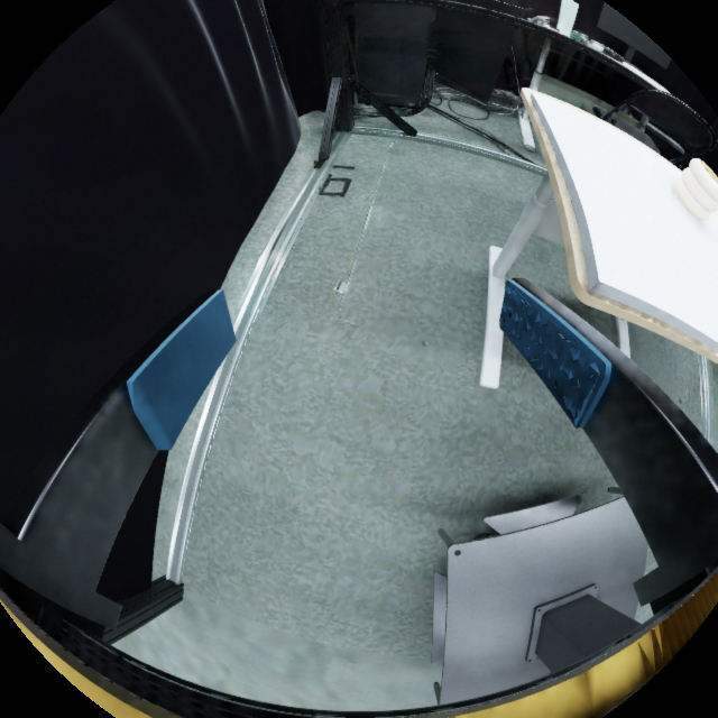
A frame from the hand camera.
What's farther from the viewpoint: the point at (175, 223) or the point at (636, 220)? Answer: the point at (175, 223)
Find the distance between the point at (132, 215) and the camera. (in centimeters) Answer: 46.4 cm
Which of the point at (390, 282) and the point at (166, 89) is at the greater distance from the camera? Answer: the point at (390, 282)
